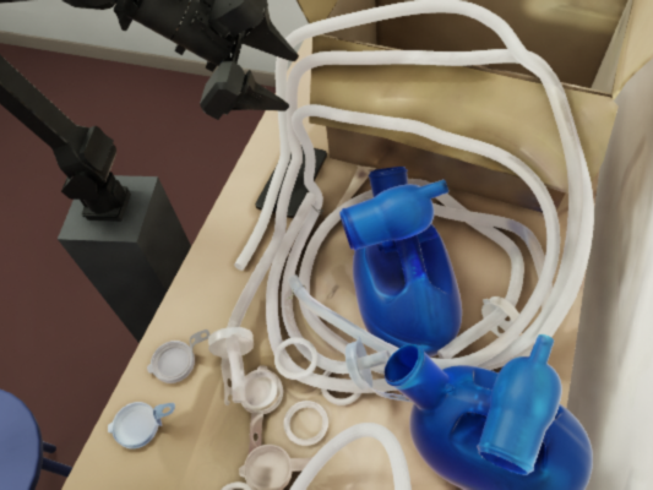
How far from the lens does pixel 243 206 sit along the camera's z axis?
106.4 cm

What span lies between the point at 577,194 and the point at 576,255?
0.251 feet

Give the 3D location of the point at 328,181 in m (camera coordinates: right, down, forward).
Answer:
(0.004, -0.107, 1.077)

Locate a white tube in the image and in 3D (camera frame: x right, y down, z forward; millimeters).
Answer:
(401, 475), at (73, 226, 622)

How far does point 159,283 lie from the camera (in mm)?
1157

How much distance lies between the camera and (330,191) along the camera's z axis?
3.493 feet

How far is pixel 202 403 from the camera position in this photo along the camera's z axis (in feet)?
2.877

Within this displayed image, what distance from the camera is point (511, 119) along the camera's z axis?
82.1 centimetres

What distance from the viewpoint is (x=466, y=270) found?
37.67 inches

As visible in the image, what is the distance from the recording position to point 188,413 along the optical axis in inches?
34.29

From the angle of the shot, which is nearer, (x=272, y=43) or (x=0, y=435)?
(x=272, y=43)

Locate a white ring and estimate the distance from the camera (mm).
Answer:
(324, 430), 838 mm

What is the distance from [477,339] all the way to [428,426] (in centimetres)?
19.2

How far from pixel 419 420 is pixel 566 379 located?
23.1 cm

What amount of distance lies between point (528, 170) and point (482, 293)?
0.680 feet

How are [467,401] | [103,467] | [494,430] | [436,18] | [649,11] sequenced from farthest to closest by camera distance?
[436,18] → [103,467] → [649,11] → [467,401] → [494,430]

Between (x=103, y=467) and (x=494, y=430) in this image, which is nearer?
(x=494, y=430)

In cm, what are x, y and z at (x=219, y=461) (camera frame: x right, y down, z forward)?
(-13.9, 28.3, 83.1)

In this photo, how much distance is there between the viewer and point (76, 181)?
38.21 inches
